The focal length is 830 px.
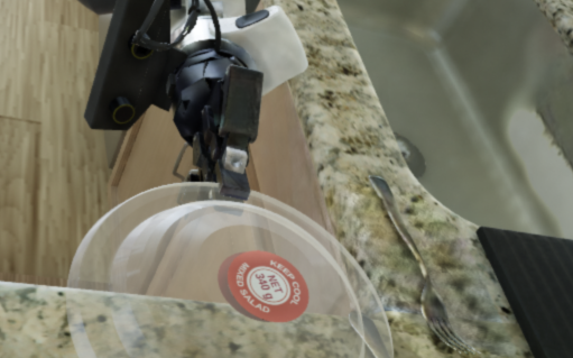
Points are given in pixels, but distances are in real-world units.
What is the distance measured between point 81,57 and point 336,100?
60.48 inches

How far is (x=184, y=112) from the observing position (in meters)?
0.684

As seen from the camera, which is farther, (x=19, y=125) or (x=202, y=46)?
(x=19, y=125)

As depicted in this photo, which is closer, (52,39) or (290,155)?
(290,155)

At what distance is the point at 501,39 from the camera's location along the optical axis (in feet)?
4.574

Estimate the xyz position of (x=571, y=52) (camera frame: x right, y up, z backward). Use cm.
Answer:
(42.2, 18.9, -125.1)

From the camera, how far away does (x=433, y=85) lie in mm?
1461

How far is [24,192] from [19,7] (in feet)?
2.365

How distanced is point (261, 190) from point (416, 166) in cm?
36.3

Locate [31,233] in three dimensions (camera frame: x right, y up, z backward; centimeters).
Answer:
(-54.4, -11.8, -174.6)

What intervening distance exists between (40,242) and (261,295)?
52.98 inches

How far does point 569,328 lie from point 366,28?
2.936 feet

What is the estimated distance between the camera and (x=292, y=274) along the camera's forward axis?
51.6 cm

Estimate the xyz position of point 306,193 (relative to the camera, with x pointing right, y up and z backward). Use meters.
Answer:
(0.021, -0.015, -0.867)

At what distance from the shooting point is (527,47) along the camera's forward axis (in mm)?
1336

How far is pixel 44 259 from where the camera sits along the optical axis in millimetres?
1711

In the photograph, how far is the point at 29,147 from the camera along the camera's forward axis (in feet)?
6.307

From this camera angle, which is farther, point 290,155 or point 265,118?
point 265,118

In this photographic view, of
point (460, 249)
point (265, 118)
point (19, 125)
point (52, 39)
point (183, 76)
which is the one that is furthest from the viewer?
point (52, 39)

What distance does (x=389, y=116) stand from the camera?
134.0 cm

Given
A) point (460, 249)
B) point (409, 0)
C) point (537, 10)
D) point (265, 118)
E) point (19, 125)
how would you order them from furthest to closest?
point (19, 125)
point (409, 0)
point (537, 10)
point (265, 118)
point (460, 249)

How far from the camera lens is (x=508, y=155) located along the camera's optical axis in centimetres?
132.8

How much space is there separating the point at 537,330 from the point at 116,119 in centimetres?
39.4
